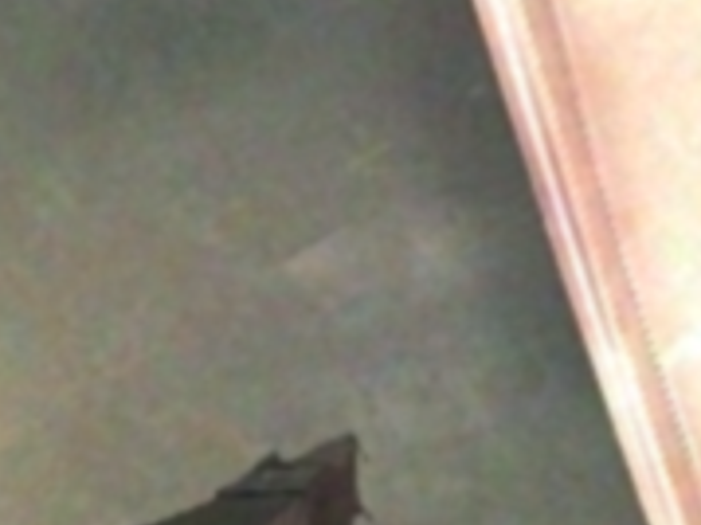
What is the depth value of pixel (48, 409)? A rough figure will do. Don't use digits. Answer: Thirty-four centimetres.
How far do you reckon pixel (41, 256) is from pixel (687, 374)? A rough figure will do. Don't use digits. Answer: Twenty-three centimetres.
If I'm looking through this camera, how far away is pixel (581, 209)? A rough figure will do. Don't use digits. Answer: Seventeen centimetres.
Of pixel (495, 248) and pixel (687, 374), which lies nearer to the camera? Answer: Pixel (687, 374).
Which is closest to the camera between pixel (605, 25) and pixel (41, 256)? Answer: Pixel (605, 25).
